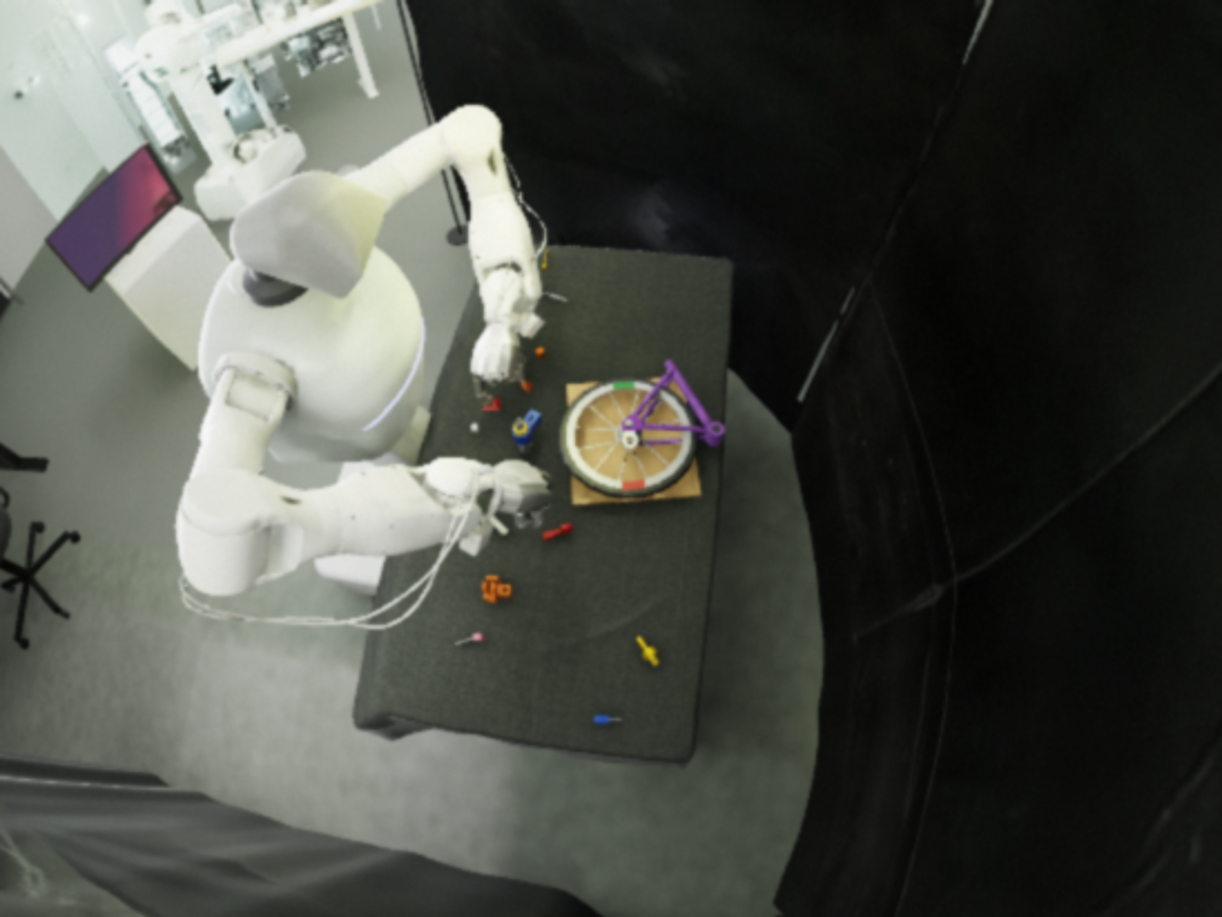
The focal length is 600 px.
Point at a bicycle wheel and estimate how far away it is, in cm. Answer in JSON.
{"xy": [629, 427], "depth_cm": 113.5}
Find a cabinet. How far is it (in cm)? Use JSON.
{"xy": [170, 273], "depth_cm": 187.1}
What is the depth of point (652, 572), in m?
1.122
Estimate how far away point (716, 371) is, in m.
1.284
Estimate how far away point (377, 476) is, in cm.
70.2
